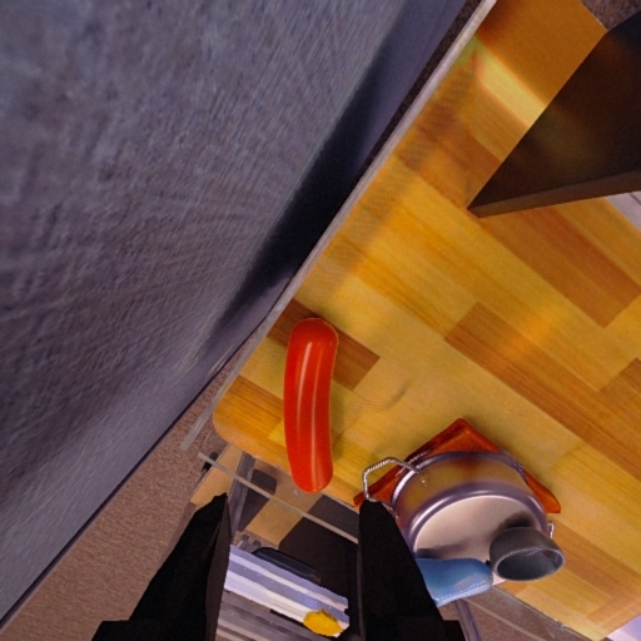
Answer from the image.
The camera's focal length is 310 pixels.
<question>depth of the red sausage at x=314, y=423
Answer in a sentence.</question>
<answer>From the viewpoint of this photo, the red sausage at x=314, y=423 is 169 millimeters away.</answer>
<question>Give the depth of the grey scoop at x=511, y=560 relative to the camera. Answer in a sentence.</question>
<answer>From the lens, the grey scoop at x=511, y=560 is about 179 millimeters away.</answer>
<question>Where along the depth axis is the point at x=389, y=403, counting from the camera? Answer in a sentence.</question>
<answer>From the lens, the point at x=389, y=403 is about 197 millimeters away.</answer>
